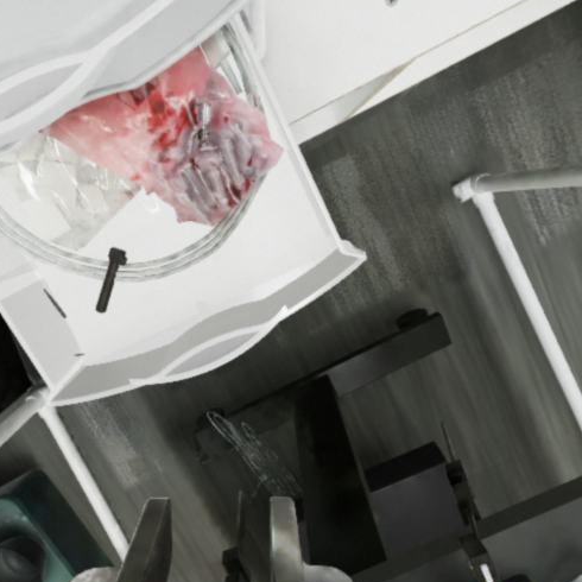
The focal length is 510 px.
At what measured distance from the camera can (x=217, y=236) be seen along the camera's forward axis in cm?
25.9

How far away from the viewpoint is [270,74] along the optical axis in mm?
305

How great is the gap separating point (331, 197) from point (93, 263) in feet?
3.080

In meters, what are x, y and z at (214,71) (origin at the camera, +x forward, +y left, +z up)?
(0.230, 0.034, 0.097)

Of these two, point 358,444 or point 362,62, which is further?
point 358,444

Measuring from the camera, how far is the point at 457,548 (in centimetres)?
44.2

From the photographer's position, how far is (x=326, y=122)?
600mm

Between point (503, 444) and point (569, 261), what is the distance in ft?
1.530

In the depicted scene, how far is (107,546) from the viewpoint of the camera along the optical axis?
4.281 ft

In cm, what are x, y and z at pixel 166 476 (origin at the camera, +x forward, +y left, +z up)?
(127.2, 31.7, -47.5)

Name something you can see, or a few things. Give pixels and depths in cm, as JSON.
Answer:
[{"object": "black rod", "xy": [116, 260], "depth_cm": 25.6}]

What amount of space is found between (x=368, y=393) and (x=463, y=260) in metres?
0.381

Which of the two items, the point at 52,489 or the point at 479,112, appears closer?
the point at 479,112

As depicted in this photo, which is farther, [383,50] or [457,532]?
[457,532]

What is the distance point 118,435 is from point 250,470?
1.127 ft

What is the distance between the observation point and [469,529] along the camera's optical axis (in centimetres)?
45.6

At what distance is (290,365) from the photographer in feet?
4.027

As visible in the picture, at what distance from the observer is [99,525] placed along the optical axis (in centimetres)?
129.2
